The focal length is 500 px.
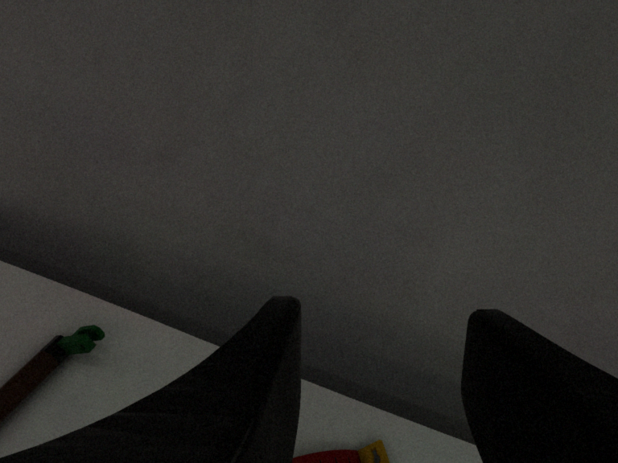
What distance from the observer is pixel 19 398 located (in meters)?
0.526

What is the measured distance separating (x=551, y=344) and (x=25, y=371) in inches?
23.02

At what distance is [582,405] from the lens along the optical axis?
60 millimetres

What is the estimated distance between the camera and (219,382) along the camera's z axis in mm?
63

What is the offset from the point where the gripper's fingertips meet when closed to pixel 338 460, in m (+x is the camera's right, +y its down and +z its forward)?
(0.016, 0.223, 0.429)

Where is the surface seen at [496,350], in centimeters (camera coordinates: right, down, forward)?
(3.3, 2.1, 8.5)

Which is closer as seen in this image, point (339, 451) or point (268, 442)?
point (268, 442)

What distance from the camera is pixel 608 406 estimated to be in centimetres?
6.0

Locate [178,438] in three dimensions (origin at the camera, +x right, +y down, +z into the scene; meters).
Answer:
(-0.012, 0.020, 0.048)

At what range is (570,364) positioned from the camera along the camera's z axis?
0.073 m

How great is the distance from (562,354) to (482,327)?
1.7cm

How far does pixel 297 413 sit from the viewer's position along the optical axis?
9.6cm

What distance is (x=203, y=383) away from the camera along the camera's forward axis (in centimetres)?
6.3

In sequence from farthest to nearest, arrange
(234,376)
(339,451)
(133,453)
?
1. (339,451)
2. (234,376)
3. (133,453)

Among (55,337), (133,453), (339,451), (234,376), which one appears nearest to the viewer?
(133,453)

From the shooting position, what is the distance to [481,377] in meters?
0.092

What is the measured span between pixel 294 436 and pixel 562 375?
49mm

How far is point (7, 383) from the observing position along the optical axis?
0.530 m

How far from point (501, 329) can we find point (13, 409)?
1.892 ft

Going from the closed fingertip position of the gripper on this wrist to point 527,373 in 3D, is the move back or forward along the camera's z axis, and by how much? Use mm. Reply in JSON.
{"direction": "back", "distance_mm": 31}

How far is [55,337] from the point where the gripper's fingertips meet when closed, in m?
0.571

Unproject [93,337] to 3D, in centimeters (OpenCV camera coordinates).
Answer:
(-23.7, 11.7, 56.0)

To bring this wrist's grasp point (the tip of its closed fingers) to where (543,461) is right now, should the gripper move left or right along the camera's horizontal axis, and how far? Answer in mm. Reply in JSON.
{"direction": "right", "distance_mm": 17}

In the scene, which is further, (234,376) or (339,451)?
(339,451)

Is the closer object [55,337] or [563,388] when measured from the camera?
[563,388]

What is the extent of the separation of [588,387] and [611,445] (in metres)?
0.015

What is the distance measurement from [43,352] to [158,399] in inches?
22.80
